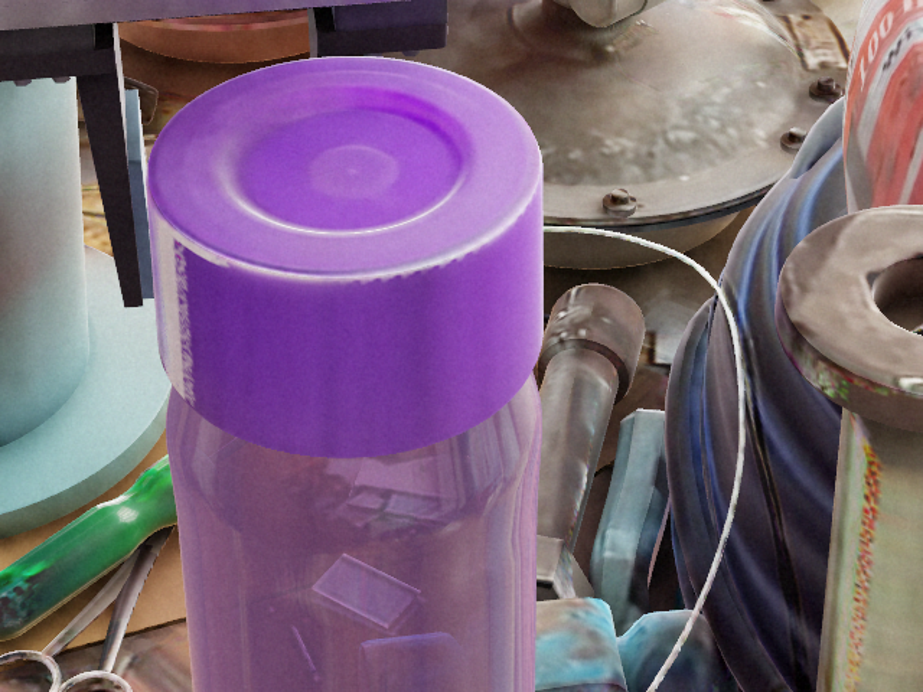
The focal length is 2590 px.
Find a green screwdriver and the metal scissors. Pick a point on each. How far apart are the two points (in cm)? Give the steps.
Green screwdriver: pixel (67, 568), depth ≈ 73.3 cm
Metal scissors: pixel (118, 587), depth ≈ 74.5 cm
Gap in the image plane ≈ 1.5 cm
Depth gap = 74.5 - 73.3 = 1.2 cm
Straight-line distance = sqrt(gap in the image plane^2 + depth gap^2) = sqrt(1.5^2 + 1.2^2) = 1.9 cm
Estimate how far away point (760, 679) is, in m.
0.665
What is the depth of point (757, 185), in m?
0.828
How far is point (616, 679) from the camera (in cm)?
67.1
